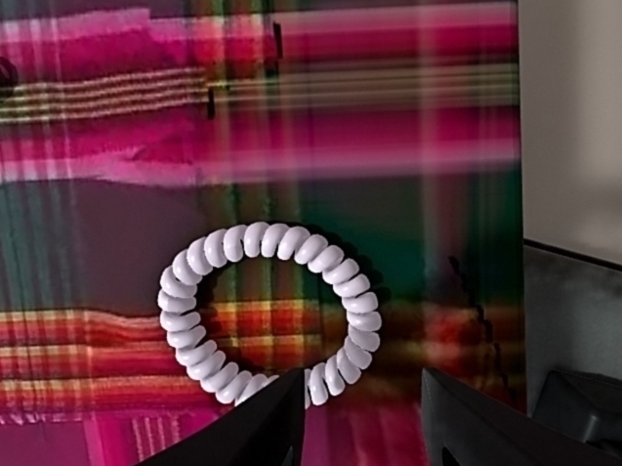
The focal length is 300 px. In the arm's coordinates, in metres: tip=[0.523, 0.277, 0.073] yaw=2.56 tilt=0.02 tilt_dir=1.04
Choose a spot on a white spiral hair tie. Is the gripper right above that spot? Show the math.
White spiral hair tie: pixel (183, 338)
Spot straight below the gripper: (360, 363)
Gap right in the picture ≈ -0.047 m
Gap up in the picture ≈ 0.008 m
Picture right, in the arm's axes = (cos(yaw), sin(yaw)) = (cos(2.56), sin(2.56)) = (-0.836, 0.549)
Picture up, in the arm's axes = (-sin(yaw), cos(yaw)) = (-0.549, -0.836)
Move = gap right × picture right + gap up × picture up = -0.047 × (-0.836, 0.549) + 0.008 × (-0.549, -0.836) = (0.035, -0.032) m
Goal = tip + move = (0.523, 0.277) + (0.035, -0.032) = (0.558, 0.245) m
Distance to move = √(0.035² + (-0.032)²) = 0.047 m
Lined up (within 0.02 m)? 0.047 ≥ 0.02, so no
